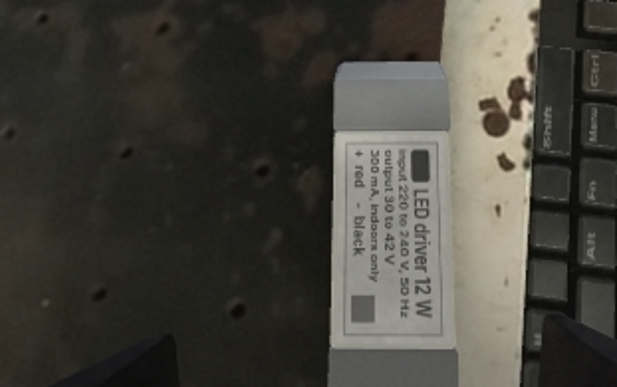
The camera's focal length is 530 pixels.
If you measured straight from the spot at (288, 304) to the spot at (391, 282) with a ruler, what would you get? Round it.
approximately 4 cm
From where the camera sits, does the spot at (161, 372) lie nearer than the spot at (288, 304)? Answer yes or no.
yes
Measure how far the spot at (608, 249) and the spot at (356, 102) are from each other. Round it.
approximately 13 cm
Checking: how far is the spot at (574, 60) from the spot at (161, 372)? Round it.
approximately 21 cm
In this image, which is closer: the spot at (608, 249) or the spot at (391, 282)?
the spot at (391, 282)
